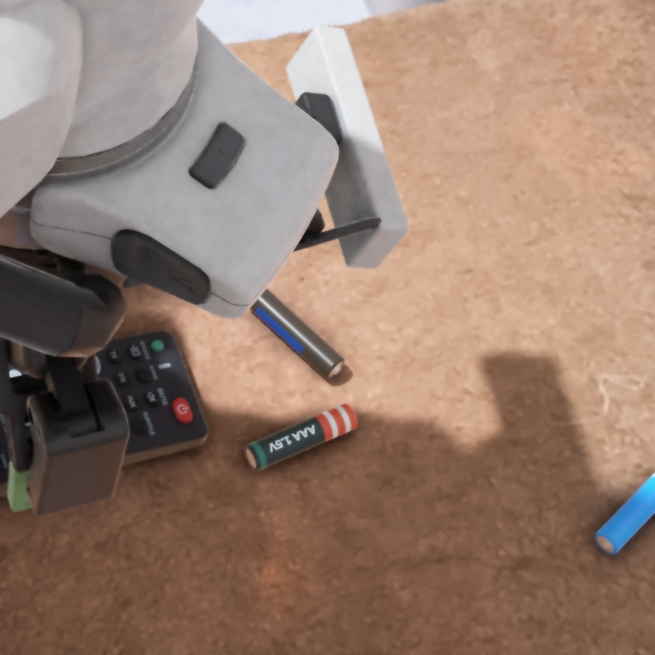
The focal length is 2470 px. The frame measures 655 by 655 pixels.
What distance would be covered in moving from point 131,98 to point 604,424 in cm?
33.9

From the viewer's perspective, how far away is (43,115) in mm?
608

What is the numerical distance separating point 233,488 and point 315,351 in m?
0.06

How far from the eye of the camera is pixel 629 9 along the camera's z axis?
1.05m

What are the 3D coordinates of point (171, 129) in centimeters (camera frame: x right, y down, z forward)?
(-4.4, -5.6, 69.8)

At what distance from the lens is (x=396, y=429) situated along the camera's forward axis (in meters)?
0.94

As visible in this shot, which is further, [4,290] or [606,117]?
[606,117]

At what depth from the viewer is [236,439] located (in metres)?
0.92

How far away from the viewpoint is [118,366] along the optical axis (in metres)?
0.92

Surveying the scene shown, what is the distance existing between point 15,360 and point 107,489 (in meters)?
0.05

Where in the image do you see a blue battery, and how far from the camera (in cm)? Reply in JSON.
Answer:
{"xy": [621, 529], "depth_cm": 91.7}

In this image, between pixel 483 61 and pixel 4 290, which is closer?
pixel 4 290

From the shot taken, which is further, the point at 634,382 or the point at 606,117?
the point at 606,117

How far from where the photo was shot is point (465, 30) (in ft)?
3.40

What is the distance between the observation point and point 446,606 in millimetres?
903

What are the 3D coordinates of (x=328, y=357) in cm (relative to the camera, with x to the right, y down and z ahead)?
(0.0, 1.2, 93.5)

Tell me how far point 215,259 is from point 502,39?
37.4 cm

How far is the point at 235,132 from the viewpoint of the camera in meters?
0.71
